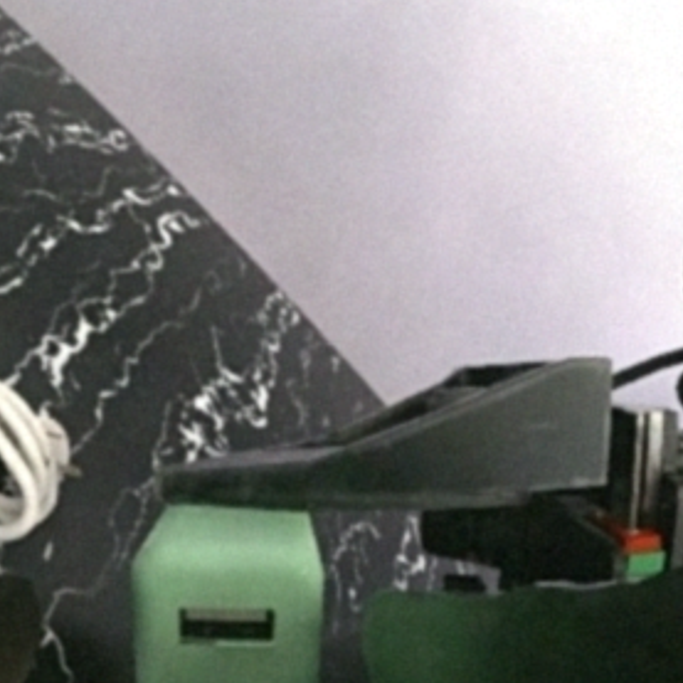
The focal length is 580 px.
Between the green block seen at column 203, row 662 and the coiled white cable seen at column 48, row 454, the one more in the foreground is the green block.
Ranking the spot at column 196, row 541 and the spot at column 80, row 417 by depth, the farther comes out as the spot at column 80, row 417.
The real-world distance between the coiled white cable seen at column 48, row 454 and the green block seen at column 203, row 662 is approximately 0.181 meters.
